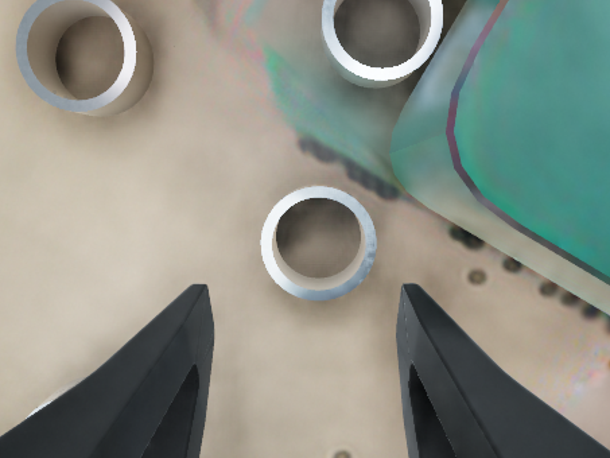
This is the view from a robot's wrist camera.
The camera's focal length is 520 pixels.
1. Find the depth of the silver ring located at (329, 287).
10.7 centimetres
2. Camera-to-spot at (299, 177) range?
11.5 centimetres
3. How much is the distance from the silver ring located at (329, 287) to the spot at (299, 177)?
2.5 centimetres
4. Depth to the spot at (7, 78), please.
11.3 centimetres
5. What's the depth to the spot at (379, 112)?
11.2 centimetres
6. If I'm looking through this camera, how far away is the spot at (473, 240)?
11.5 centimetres
